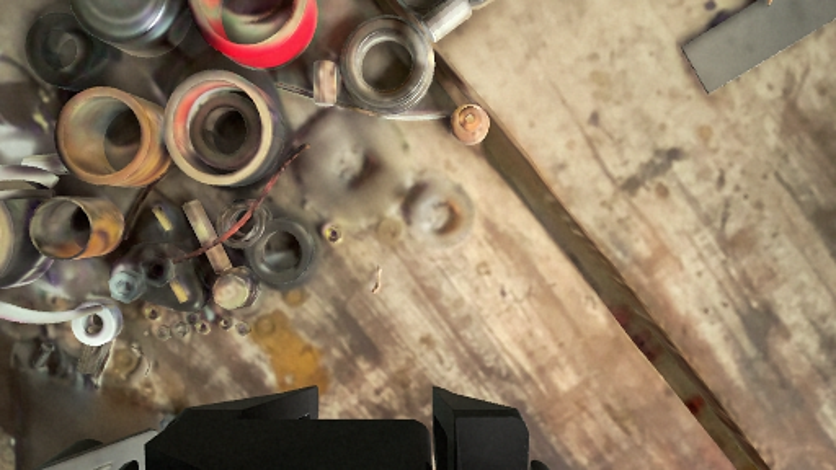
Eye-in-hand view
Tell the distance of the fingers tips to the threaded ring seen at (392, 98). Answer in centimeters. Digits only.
13.6
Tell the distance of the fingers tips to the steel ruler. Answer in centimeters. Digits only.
22.7
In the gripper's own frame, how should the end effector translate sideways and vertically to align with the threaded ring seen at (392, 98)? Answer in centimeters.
right 0.8; up 13.5
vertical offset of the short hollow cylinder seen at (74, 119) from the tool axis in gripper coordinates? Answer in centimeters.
up 12.6
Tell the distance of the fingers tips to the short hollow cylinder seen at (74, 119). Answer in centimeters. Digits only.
18.4
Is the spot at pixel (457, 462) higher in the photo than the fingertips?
no
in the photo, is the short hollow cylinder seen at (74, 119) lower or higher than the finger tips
higher
